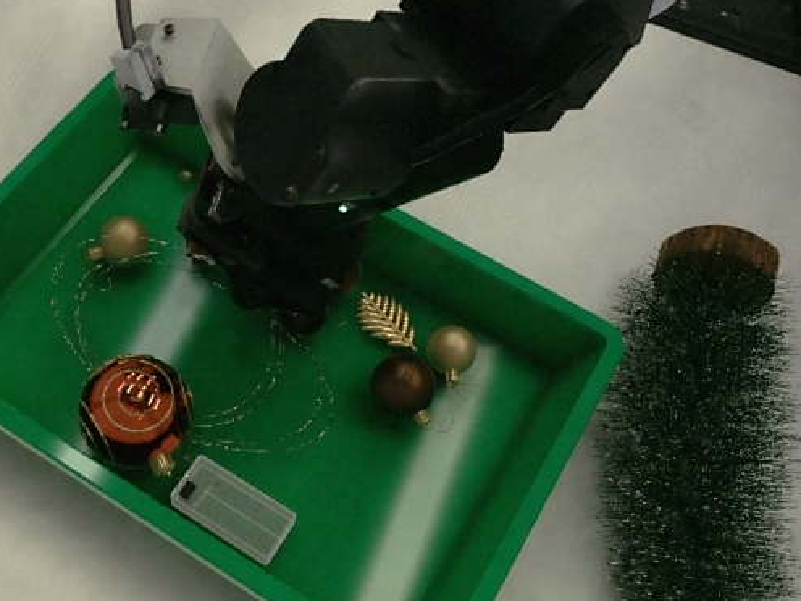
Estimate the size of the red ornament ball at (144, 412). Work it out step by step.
Real span ≈ 6.5 cm
Endpoints: (77, 397), (191, 423)
Apparent span = √((191 - 77)² + (423 - 397)²) = 117 px
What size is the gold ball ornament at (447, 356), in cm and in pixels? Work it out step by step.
Real span ≈ 3.0 cm
Endpoints: (435, 369), (470, 334)
Apparent span = √((470 - 435)² + (369 - 334)²) = 49 px
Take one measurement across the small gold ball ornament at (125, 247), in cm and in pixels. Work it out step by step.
Real span ≈ 3.2 cm
Endpoints: (100, 232), (143, 259)
Apparent span = √((143 - 100)² + (259 - 232)²) = 51 px
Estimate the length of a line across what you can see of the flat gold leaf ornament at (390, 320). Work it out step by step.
Real span ≈ 3.5 cm
Endpoints: (360, 313), (413, 326)
Apparent span = √((413 - 360)² + (326 - 313)²) = 55 px
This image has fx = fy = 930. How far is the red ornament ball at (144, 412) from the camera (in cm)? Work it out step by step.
Depth = focal length × real span / apparent span = 930 × 6.5 / 117 = 51.7 cm
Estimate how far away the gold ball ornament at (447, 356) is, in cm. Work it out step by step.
Depth = focal length × real span / apparent span = 930 × 3.0 / 49 = 56.9 cm
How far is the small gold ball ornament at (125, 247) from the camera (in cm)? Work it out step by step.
Depth = focal length × real span / apparent span = 930 × 3.2 / 51 = 58.4 cm
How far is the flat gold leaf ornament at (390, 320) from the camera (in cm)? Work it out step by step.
Depth = focal length × real span / apparent span = 930 × 3.5 / 55 = 59.2 cm
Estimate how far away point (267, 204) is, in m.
0.467
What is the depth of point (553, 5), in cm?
34.4
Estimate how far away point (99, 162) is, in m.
0.621
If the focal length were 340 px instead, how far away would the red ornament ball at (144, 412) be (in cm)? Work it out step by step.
Depth = focal length × real span / apparent span = 340 × 6.5 / 117 = 18.9 cm
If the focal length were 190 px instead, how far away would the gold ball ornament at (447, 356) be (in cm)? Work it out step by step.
Depth = focal length × real span / apparent span = 190 × 3.0 / 49 = 11.6 cm
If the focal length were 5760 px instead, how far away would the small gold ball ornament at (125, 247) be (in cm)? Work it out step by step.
Depth = focal length × real span / apparent span = 5760 × 3.2 / 51 = 361.4 cm
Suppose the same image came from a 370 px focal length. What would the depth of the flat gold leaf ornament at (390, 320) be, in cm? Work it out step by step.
Depth = focal length × real span / apparent span = 370 × 3.5 / 55 = 23.5 cm
